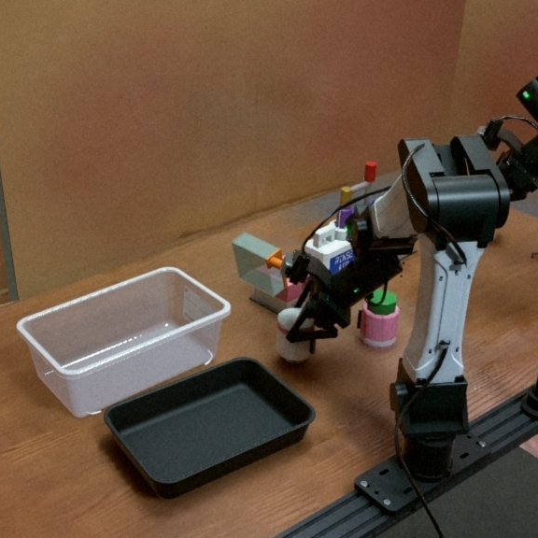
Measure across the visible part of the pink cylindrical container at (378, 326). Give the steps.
Physical size ≈ 6.6 cm
Opposite edges: (356, 324), (396, 328)
Apparent size = sqrt((396 - 356)^2 + (328 - 324)^2) = 40 px
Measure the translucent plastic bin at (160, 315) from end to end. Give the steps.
Physical size ≈ 32.6 cm
Opposite edges: (37, 374), (228, 302)
Apparent size = sqrt((228 - 37)^2 + (374 - 302)^2) = 204 px
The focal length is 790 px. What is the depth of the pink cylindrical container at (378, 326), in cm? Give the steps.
Depth = focal length * physical size / apparent size = 790 * 6.6 / 40 = 130.3 cm
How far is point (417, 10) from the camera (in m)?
1.823
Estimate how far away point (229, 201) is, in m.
1.731
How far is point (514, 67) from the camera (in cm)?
185.0
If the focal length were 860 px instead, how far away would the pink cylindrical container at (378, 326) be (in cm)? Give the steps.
Depth = focal length * physical size / apparent size = 860 * 6.6 / 40 = 141.9 cm
